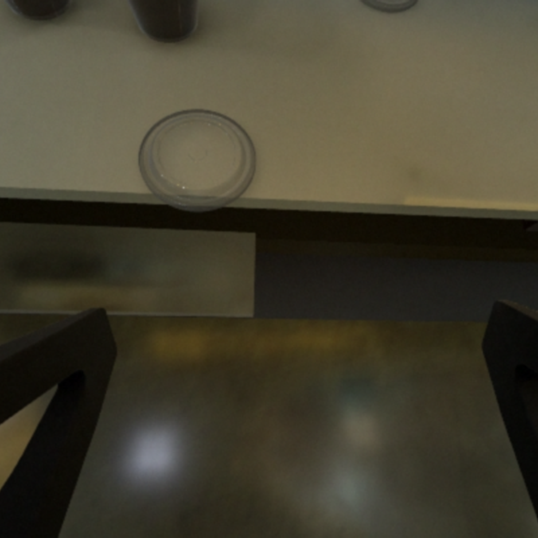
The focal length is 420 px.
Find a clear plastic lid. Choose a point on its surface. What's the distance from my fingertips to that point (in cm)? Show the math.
Where the fingertips would meet: at (296, 326), depth ≈ 9.9 cm
Clear plastic lid: at (197, 188), depth ≈ 32.2 cm
Ahead = object depth - fingertip depth = 32.2 - 9.9 = 22.3 cm
Right of the fingertips ≈ -7.8 cm
Down from the fingertips ≈ -7.6 cm
Distance = sqrt(ahead^2 + right^2 + down^2) = sqrt(22.3^2 + (-7.8)^2 + (-7.6)^2) = 24.8 cm
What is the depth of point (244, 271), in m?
0.445
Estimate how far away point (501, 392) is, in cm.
9.0
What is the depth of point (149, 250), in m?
0.438
